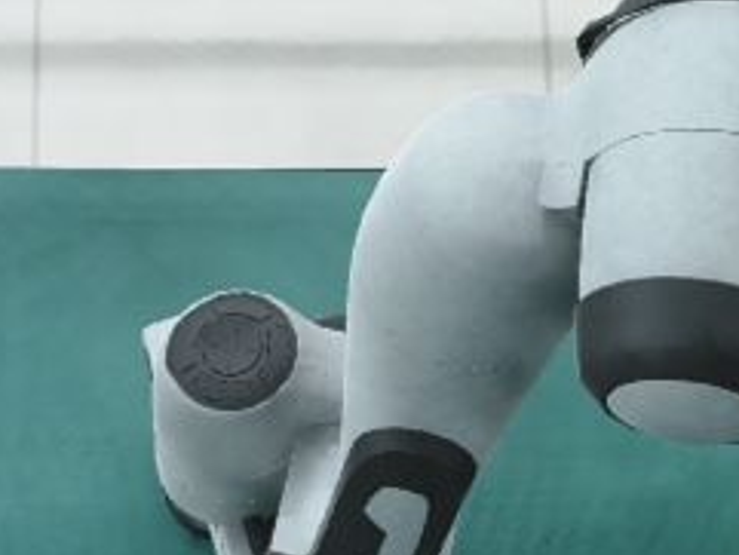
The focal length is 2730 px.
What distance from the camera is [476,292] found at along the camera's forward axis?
3.876 feet

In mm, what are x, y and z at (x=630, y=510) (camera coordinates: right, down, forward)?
(166, 149, 1741)

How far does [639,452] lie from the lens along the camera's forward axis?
175.6cm

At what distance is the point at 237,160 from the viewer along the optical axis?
263.6cm

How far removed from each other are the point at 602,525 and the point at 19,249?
0.421 m

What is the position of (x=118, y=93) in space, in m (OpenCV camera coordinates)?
(-0.245, -0.179, 2.658)

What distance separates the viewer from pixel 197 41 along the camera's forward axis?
2.684 meters

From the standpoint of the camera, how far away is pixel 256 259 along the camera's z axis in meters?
1.797

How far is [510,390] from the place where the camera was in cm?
127.6

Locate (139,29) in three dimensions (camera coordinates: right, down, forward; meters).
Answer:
(-0.226, -0.244, 2.687)

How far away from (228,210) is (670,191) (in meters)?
0.737

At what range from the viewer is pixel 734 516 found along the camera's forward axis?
1741mm

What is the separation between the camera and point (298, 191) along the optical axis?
1.817 metres

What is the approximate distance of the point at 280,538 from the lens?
4.781 feet
